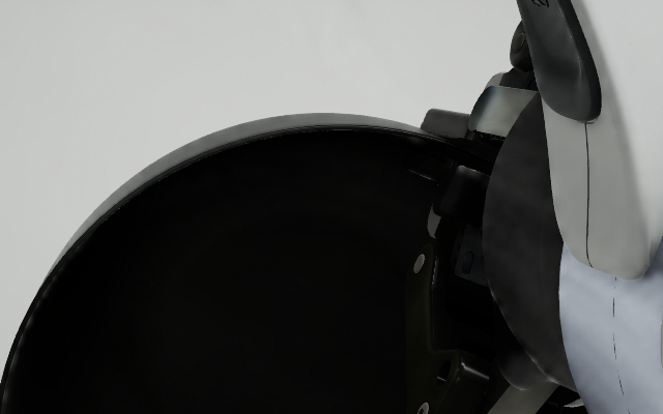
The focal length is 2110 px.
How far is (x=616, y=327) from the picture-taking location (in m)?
0.33

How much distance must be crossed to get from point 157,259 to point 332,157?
0.06m

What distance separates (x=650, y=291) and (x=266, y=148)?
25.8 centimetres

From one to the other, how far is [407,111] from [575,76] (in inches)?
22.36

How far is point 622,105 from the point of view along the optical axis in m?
0.32

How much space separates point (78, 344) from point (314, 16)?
365 millimetres

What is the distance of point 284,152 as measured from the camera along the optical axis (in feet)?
1.88

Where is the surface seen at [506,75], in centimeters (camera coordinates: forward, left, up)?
(50.5, -4.2, 3.2)

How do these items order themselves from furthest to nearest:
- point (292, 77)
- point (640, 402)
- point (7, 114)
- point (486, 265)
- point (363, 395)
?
point (292, 77) → point (7, 114) → point (363, 395) → point (486, 265) → point (640, 402)

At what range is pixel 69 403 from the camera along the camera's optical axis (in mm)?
582

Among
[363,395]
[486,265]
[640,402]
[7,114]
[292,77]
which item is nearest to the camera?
[640,402]

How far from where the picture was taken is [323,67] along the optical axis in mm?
892

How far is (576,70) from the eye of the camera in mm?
333

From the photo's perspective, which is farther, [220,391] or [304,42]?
[304,42]

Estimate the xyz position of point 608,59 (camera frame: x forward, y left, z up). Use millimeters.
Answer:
(322, -42, 23)

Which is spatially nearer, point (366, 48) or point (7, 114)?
point (7, 114)

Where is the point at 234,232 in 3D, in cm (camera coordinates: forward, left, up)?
(58.4, 2.7, -0.7)

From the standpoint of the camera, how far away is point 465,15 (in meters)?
0.98

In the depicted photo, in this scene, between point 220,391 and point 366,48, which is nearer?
point 220,391

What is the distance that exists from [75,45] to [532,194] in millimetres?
457

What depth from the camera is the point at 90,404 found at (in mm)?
588

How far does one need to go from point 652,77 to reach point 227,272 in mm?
279

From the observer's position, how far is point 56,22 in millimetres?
822
